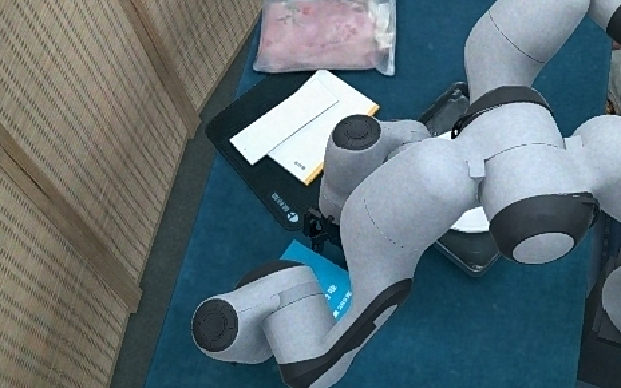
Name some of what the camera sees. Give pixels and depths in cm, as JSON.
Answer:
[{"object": "pinkish plastic bag", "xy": [308, 23], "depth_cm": 174.6}, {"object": "thin white notebook", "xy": [308, 150], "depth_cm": 164.6}, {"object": "thin white rectangle", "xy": [280, 130], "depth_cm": 166.6}]

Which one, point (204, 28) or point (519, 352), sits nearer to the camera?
point (519, 352)

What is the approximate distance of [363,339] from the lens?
1109 mm

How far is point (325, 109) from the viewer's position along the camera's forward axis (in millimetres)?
1674

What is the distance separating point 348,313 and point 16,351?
0.908 meters

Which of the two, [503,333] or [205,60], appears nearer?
[503,333]

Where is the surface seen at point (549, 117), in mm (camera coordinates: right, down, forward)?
(275, -88, 993)

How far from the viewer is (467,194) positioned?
0.961 meters

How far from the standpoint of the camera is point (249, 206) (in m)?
1.623

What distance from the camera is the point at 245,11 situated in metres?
2.538

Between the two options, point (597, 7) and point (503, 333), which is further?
point (503, 333)

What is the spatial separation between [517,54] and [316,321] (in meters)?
0.448

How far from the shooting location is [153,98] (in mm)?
2202

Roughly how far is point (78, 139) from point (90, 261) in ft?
1.003

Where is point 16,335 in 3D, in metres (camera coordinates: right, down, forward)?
(-0.567, 0.272, 1.728)

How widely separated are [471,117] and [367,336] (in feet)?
1.019

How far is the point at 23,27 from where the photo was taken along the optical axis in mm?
1578

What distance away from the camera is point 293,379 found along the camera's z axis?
1.153 meters
